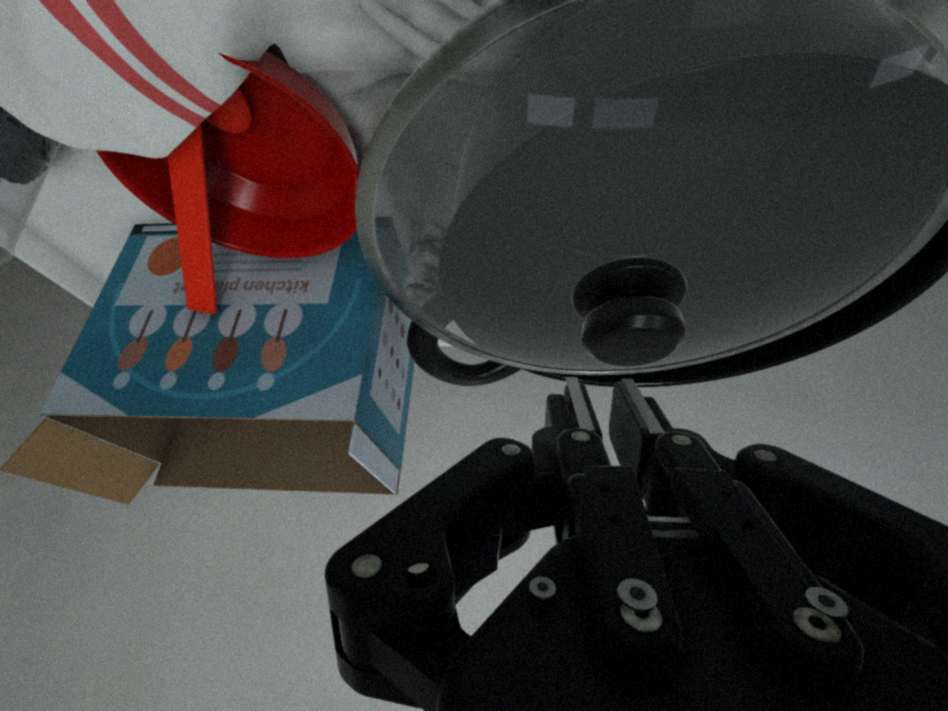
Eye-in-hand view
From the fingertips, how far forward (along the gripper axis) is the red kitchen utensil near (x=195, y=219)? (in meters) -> 0.149 meters.
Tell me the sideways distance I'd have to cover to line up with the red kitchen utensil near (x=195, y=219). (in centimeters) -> Left 23.0 centimeters.
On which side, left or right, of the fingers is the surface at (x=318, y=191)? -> Left.
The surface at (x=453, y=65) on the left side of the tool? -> Yes.
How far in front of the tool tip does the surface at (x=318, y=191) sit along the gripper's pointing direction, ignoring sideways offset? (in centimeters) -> 20.6 centimeters.
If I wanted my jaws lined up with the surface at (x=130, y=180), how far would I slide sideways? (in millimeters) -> Left 270 millimeters.
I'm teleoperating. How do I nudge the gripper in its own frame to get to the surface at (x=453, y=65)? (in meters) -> Left 0.052 meters, up 0.110 meters and forward 0.025 meters.
